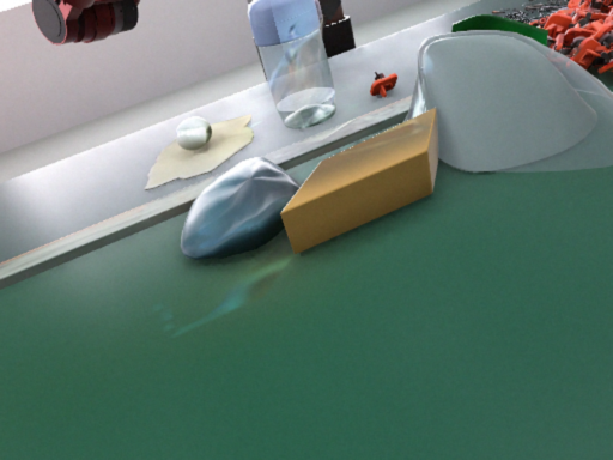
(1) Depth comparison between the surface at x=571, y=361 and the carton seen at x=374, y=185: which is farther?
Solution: Of the surface at x=571, y=361 and the carton seen at x=374, y=185, the more remote from the camera is the carton seen at x=374, y=185.
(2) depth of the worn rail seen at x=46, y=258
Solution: In camera coordinates, the worn rail seen at x=46, y=258 has a depth of 46.3 centimeters.
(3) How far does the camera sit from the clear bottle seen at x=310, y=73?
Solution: From the viewpoint of this photo, the clear bottle seen at x=310, y=73 is 52.7 centimeters away.
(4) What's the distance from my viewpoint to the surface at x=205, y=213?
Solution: The camera is separated from the surface at x=205, y=213 by 41.6 centimeters.
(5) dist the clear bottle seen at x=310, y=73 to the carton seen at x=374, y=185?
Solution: The vector from the clear bottle seen at x=310, y=73 to the carton seen at x=374, y=185 has a length of 22.4 centimeters.
